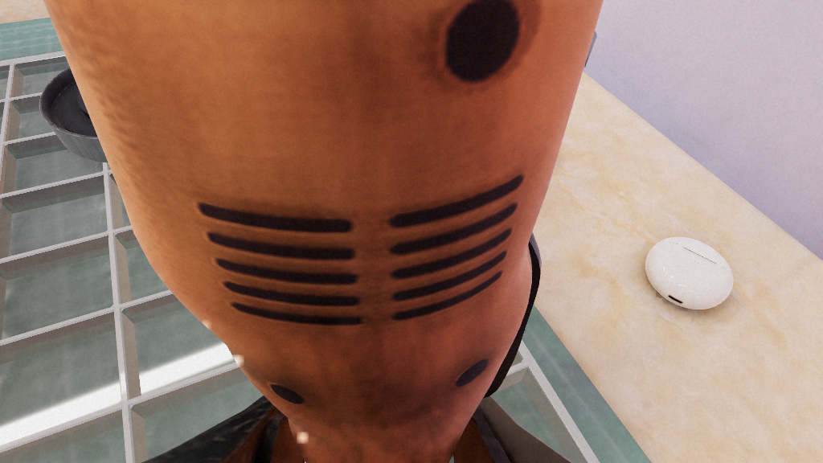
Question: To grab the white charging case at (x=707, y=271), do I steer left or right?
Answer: Right.

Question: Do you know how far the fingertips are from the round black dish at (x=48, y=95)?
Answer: 13.2 inches.

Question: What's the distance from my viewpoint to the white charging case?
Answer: 11.6 inches.

